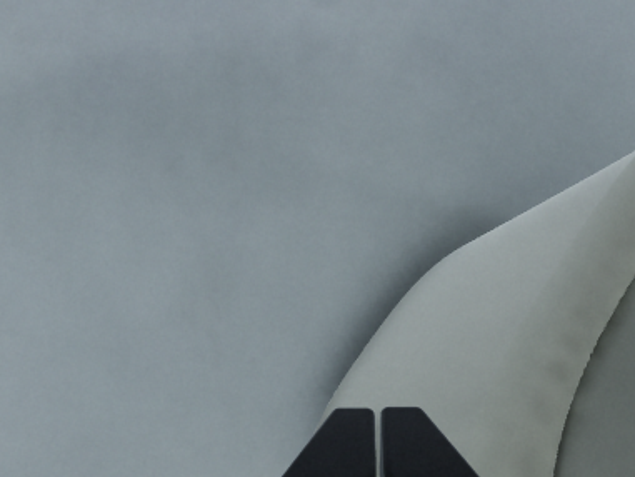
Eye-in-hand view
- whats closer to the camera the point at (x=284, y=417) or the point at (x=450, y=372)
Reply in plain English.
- Of the point at (x=284, y=417) and the point at (x=450, y=372), the camera is closer to the point at (x=450, y=372).
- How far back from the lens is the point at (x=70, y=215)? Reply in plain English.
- The distance between the lens and the point at (x=70, y=215) is 28.3 centimetres.
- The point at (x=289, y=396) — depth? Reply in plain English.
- The point at (x=289, y=396) sits 28.9 centimetres from the camera.
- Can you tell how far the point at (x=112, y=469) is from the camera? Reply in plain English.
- Seen from the camera, the point at (x=112, y=469) lies at a depth of 27.5 centimetres.
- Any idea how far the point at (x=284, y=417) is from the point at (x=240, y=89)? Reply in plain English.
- The straight-line distance between the point at (x=284, y=417) and the point at (x=240, y=89) is 8.5 centimetres.
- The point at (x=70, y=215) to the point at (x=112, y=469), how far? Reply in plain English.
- As the crow flies, the point at (x=70, y=215) to the point at (x=112, y=469) is 6.1 centimetres.
